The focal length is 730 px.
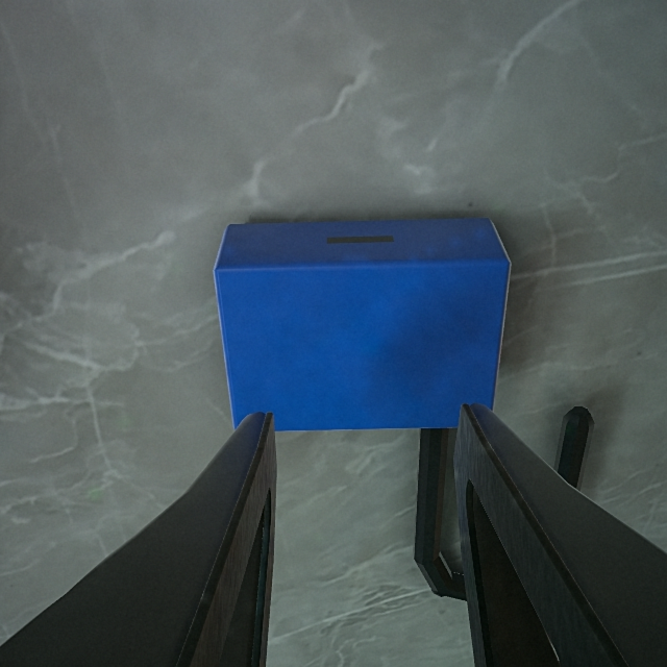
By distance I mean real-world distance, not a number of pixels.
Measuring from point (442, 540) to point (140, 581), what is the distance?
15.3 cm

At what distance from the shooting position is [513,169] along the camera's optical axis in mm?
163

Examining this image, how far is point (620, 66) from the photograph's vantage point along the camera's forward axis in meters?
0.153

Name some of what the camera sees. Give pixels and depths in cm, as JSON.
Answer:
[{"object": "padlock", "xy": [340, 340], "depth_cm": 15.5}]

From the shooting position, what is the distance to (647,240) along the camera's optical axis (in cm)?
17.1

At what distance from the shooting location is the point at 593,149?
0.529ft

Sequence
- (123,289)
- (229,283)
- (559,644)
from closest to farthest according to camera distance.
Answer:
(559,644) → (229,283) → (123,289)

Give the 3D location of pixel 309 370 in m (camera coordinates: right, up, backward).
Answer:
(-0.005, -0.008, -0.160)

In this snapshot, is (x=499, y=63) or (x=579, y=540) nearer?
(x=579, y=540)

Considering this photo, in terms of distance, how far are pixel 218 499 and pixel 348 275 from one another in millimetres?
66

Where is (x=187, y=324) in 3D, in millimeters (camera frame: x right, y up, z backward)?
(-36, 2, -181)

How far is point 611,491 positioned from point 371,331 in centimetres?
9.7

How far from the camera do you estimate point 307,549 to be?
0.215 m

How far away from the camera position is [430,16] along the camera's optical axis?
149 mm

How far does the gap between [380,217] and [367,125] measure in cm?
2.1

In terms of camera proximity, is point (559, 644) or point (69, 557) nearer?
point (559, 644)

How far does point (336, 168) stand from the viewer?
0.163 metres

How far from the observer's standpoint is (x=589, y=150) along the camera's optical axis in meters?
0.161
